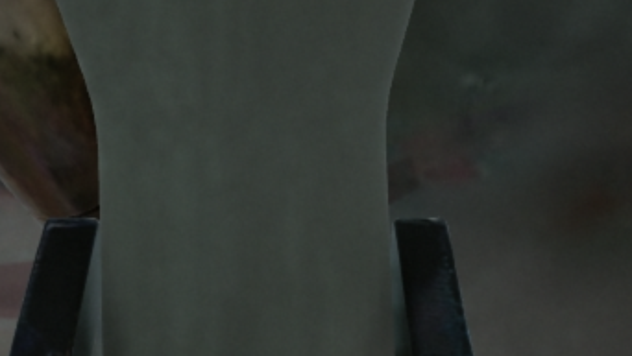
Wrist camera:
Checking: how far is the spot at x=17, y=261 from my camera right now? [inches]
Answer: 9.0 inches
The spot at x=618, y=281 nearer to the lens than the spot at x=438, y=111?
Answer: no
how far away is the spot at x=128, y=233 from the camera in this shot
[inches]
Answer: 5.3 inches
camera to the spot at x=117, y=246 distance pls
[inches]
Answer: 5.4 inches
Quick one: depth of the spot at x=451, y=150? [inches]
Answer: 8.2 inches
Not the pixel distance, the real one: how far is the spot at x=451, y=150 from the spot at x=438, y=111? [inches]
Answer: 0.4 inches
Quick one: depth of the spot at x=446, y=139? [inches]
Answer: 8.1 inches
